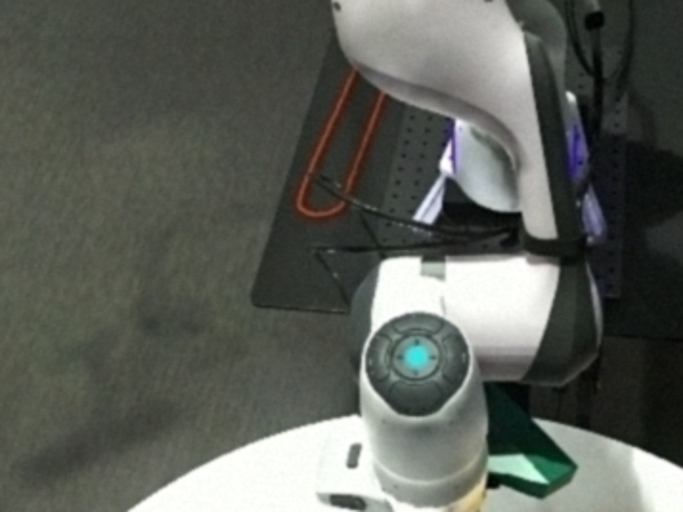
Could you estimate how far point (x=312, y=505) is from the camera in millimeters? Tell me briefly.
Roughly 1043 millimeters.
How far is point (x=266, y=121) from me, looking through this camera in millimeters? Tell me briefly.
2588 millimeters, roughly.
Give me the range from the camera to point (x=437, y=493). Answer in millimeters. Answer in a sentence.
I'd say 681 millimeters.
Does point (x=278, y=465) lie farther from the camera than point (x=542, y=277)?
Yes
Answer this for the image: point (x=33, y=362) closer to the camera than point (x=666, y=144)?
No
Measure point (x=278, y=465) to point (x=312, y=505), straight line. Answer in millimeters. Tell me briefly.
Somewhere around 66 millimeters.
